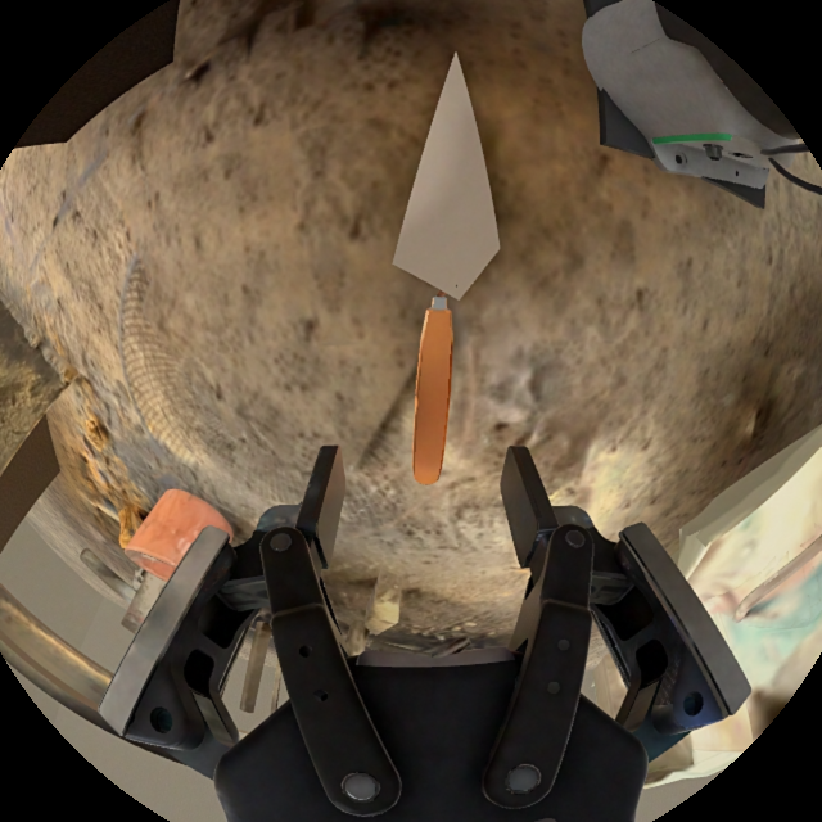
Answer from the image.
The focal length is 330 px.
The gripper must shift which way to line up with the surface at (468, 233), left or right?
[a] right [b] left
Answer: [a] right
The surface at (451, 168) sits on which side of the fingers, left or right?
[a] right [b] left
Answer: [a] right
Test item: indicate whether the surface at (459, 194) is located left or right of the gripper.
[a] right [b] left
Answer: [a] right
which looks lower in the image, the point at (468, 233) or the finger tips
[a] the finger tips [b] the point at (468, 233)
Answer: [a] the finger tips
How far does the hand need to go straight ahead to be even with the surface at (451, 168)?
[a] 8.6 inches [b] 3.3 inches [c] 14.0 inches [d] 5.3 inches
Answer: [d] 5.3 inches
